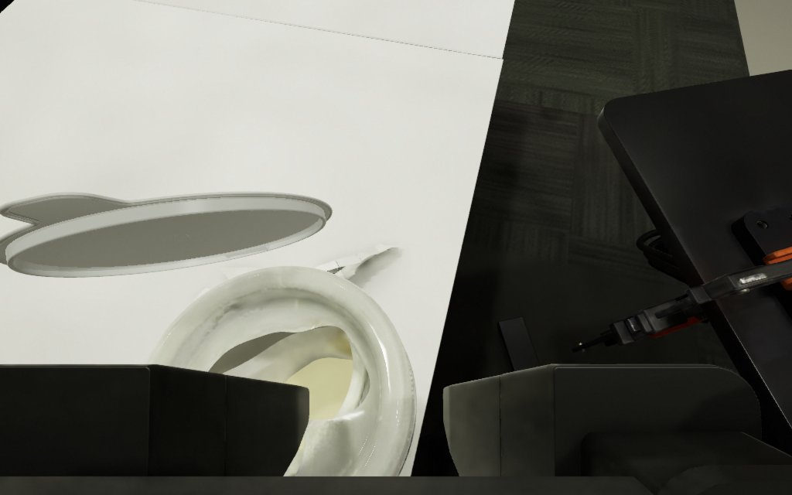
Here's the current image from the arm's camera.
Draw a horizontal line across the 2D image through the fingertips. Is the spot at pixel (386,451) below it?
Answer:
yes
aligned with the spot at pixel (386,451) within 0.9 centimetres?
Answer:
no
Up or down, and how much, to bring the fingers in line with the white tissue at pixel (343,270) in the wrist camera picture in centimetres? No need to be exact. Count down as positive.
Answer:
-4
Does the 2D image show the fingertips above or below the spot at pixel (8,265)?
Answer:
below
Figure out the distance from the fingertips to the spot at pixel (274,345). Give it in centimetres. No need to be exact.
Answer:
12
